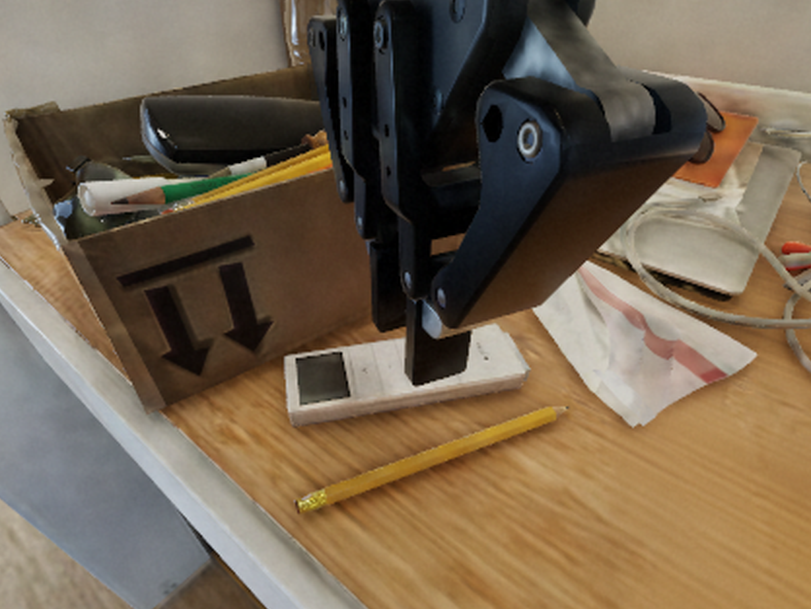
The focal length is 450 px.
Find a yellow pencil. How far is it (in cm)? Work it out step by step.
Location: (403, 467)
Edges: (296, 507), (566, 406)
Span in pixels = √((566 - 296)² + (507 - 406)²) = 288 px
Physical span ≈ 14.5 cm
Distance = focal length × physical span / span in pixels = 450 × 14.5 / 288 = 22.7 cm
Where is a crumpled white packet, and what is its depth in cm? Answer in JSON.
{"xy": [609, 327], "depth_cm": 27.3}
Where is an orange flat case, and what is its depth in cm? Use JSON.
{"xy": [730, 143], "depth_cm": 42.8}
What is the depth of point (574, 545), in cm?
19.3
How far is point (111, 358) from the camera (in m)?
0.282
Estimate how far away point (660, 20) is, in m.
0.495
